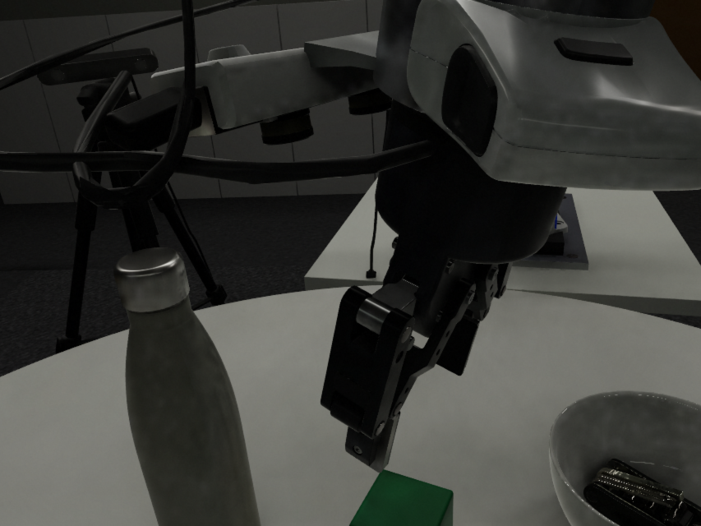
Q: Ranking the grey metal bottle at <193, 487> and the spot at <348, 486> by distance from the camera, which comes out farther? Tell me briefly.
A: The spot at <348, 486> is farther.
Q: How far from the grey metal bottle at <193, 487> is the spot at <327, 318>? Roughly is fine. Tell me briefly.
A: Close to 16 in.
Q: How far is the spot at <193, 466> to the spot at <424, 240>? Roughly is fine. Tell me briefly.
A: I'd say 9 in.
